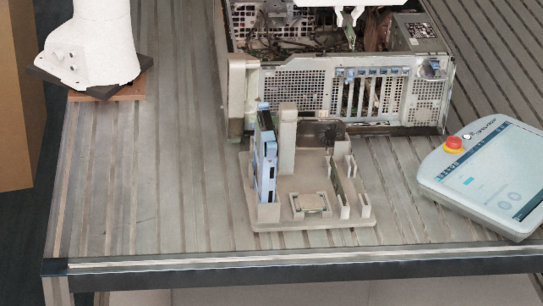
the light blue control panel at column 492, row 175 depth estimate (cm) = 152
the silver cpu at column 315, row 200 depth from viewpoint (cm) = 147
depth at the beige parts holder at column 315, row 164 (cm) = 158
